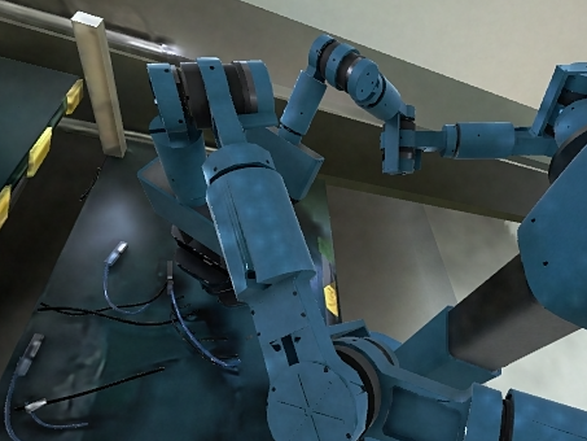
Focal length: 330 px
* **the black box located at (192, 267) z distance from camera:** 64 cm
* **greater camera distance (the surface at (456, 372), the surface at (346, 178)):** the surface at (346, 178)
* **the surface at (233, 121) depth value:** 32 cm
* **lens-to-surface at (207, 44) distance:** 144 cm
* **shallower of the surface at (471, 105) and the surface at (314, 280):** the surface at (314, 280)
* **3D dist the surface at (74, 165) to the black box located at (192, 267):** 158 cm
* **the surface at (74, 165) depth value:** 192 cm
